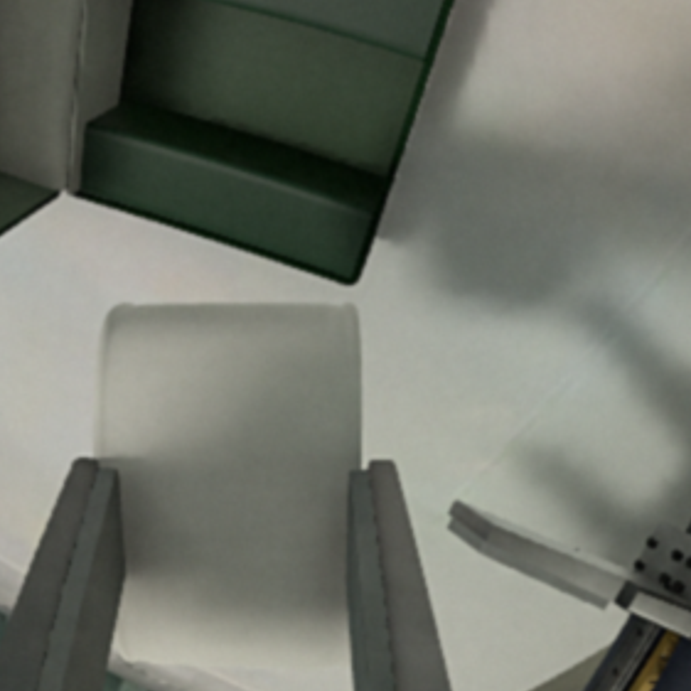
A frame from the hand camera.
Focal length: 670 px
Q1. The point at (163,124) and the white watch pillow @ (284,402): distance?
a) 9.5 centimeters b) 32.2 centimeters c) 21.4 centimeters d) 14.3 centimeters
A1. d

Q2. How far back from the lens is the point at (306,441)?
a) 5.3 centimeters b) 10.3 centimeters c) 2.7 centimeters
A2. b

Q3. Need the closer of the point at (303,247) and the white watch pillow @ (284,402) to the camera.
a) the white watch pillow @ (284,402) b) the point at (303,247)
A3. a

